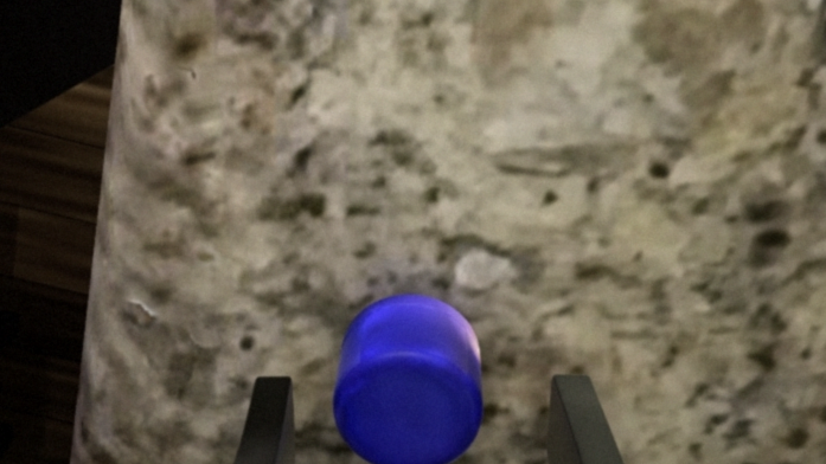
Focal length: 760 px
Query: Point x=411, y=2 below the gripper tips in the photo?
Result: No.
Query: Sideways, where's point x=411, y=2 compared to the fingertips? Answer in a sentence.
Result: The off-center distance of point x=411, y=2 from the gripper centerline is 0.1 inches left.
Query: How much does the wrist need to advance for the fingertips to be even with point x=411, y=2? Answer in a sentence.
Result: The forward offset of point x=411, y=2 from the gripper's fingertips along the gripper's axis is 0.4 inches.
